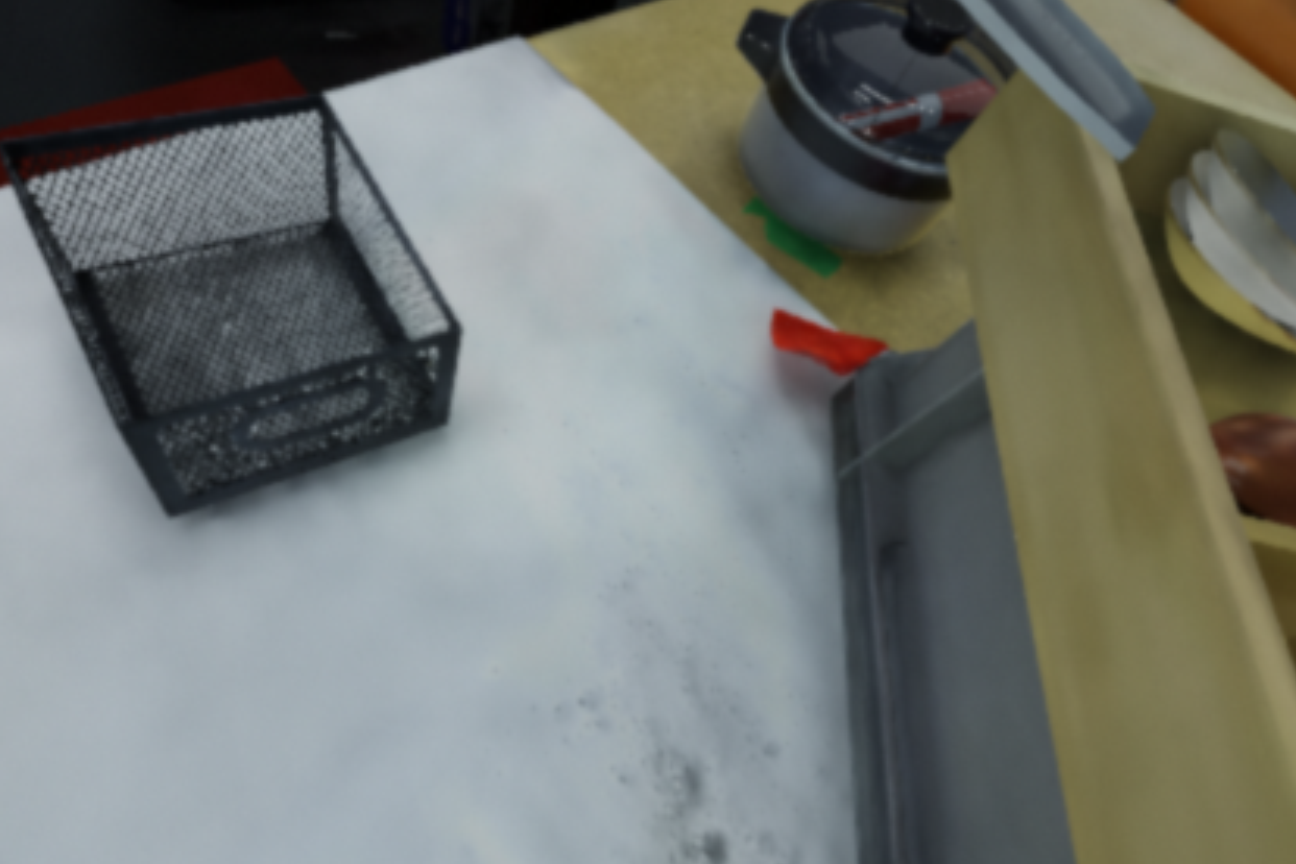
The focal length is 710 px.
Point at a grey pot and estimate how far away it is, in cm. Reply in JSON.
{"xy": [846, 214], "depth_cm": 35.4}
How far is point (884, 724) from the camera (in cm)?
24.2
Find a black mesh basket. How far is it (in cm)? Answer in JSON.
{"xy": [145, 433], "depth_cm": 19.3}
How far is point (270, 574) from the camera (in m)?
0.239
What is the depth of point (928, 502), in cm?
27.1
